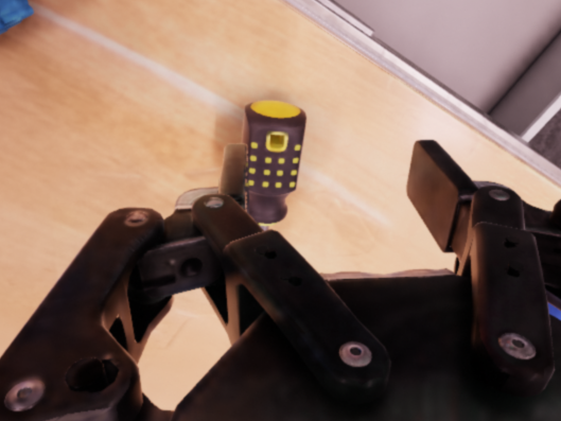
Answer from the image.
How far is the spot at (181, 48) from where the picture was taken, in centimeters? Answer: That's 20.9 cm.
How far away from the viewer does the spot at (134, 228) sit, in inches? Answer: It's about 4.1 in away.
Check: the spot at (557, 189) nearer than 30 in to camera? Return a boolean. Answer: True
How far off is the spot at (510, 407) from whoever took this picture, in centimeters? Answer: That's 7.1 cm.
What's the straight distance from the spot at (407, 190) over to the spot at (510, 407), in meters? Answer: Just about 0.103 m.
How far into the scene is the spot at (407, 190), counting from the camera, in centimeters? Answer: Roughly 16.6 cm from the viewpoint.
